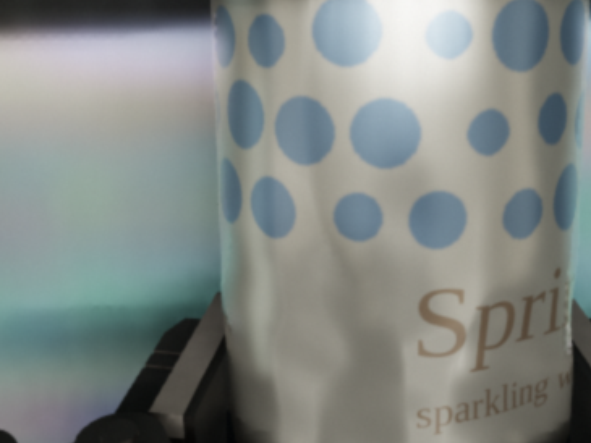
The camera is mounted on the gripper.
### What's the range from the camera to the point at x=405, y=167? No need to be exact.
I'd say 11 cm.

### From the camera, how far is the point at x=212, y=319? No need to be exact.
It's 16 cm away.

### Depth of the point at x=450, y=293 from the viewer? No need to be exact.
Depth: 12 cm.

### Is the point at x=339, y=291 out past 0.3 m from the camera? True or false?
false

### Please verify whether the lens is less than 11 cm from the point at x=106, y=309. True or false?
false

